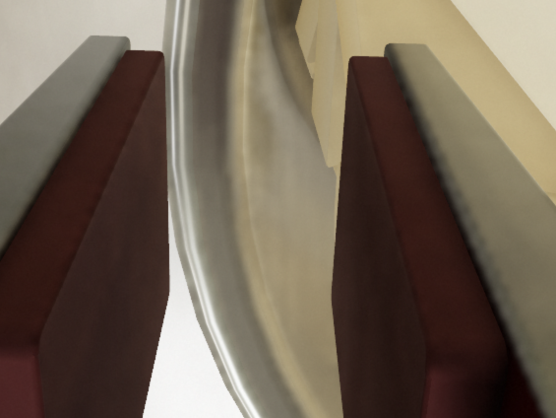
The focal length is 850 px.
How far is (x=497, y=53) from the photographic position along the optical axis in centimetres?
8.8

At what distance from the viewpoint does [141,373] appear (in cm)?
6.1

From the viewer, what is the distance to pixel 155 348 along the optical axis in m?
0.069

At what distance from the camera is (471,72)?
0.116 metres

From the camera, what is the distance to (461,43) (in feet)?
0.373

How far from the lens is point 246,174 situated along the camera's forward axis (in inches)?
3.64

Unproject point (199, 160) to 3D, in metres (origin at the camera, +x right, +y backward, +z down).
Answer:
(-0.008, -0.087, -0.005)

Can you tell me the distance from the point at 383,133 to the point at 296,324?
0.062 m

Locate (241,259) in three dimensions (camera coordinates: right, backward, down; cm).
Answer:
(-0.4, -9.3, 0.6)

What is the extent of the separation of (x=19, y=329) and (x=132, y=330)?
0.079 feet

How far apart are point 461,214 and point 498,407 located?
11 mm

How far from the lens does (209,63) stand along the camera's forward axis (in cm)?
8.3

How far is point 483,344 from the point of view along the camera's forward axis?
0.033m

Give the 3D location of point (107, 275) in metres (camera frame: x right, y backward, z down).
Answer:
(-0.009, -0.047, 0.004)

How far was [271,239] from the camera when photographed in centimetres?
11.2
